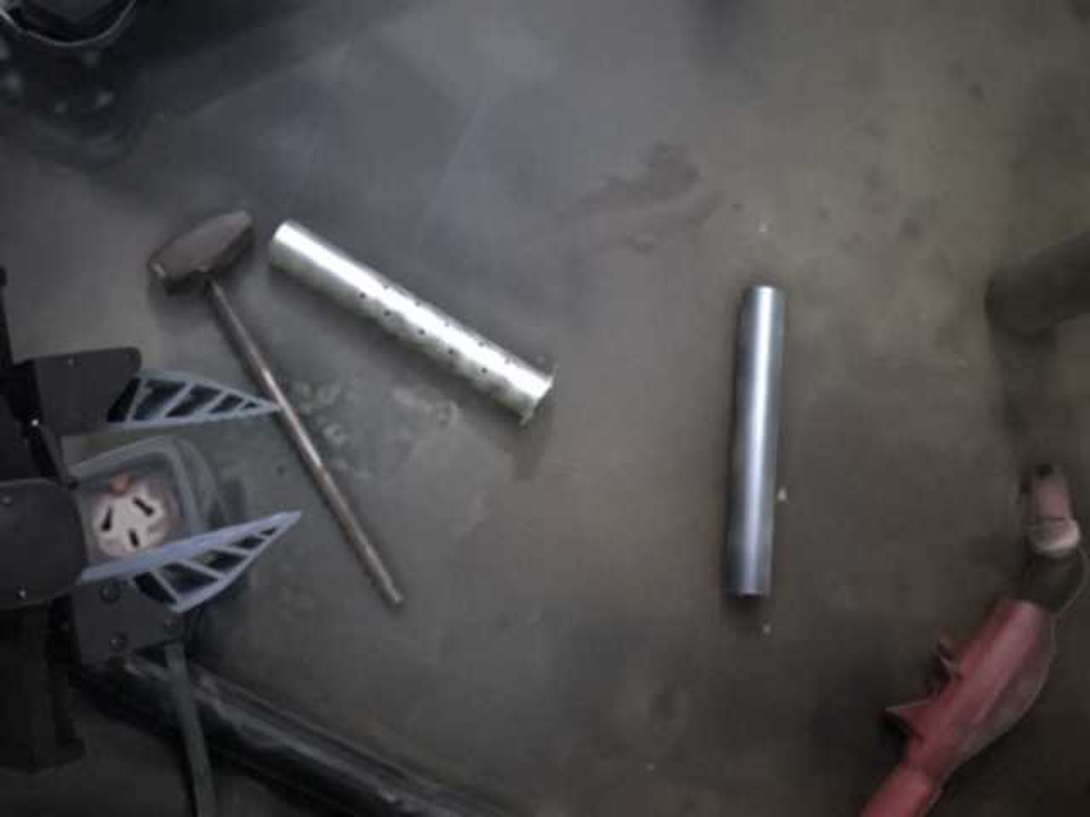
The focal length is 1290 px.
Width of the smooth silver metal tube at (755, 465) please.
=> around 2.1 cm
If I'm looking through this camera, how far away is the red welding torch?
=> around 64.5 cm
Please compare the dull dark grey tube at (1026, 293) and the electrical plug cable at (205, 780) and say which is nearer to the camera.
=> the electrical plug cable
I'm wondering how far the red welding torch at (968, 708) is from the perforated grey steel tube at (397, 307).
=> around 34.6 cm
